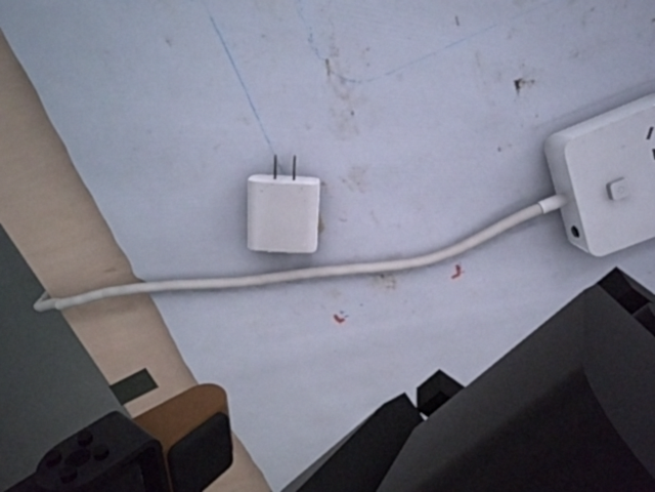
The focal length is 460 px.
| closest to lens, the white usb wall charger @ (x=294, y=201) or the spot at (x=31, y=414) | the white usb wall charger @ (x=294, y=201) |
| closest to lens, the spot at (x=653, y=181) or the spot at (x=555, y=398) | the spot at (x=555, y=398) |
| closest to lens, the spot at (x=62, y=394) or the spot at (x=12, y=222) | the spot at (x=12, y=222) |
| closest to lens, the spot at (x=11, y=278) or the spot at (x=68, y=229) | the spot at (x=68, y=229) |
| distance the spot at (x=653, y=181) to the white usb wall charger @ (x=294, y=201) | 23.3 cm |
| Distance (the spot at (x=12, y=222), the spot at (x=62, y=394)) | 99.9 cm |
